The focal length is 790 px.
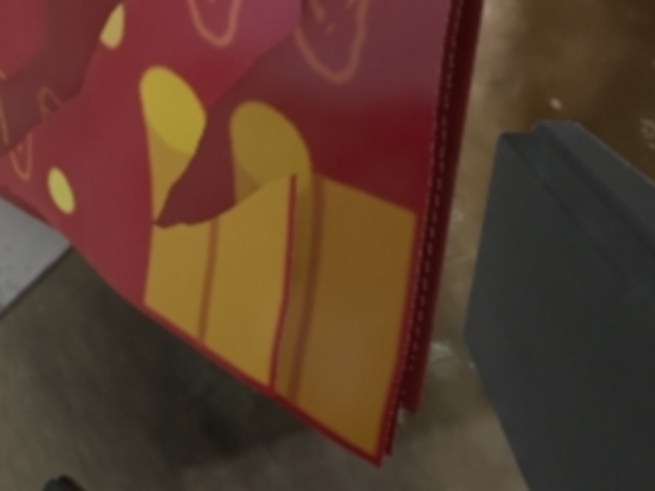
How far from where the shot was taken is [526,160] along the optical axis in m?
0.066

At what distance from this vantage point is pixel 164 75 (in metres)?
0.144

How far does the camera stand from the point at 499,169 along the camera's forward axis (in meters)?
0.072

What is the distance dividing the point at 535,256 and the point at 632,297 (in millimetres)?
15

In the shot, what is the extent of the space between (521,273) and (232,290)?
3.80 inches

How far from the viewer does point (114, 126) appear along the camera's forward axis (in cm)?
16.6

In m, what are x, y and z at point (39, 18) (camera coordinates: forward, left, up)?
(0.170, 0.066, 0.052)

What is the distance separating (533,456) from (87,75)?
0.443 feet

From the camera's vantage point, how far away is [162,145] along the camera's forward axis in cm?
15.7

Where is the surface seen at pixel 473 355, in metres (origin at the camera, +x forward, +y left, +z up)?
(0.079, -0.013, -0.010)

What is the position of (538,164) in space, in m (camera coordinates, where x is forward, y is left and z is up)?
(0.065, -0.016, 0.007)

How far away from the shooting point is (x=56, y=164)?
0.622 feet

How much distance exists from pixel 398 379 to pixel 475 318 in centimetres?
6.0

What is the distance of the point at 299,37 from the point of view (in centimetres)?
12.2

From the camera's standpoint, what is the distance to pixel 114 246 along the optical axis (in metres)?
0.182

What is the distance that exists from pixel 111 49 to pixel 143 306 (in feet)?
0.190

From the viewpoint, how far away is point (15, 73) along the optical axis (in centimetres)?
19.1
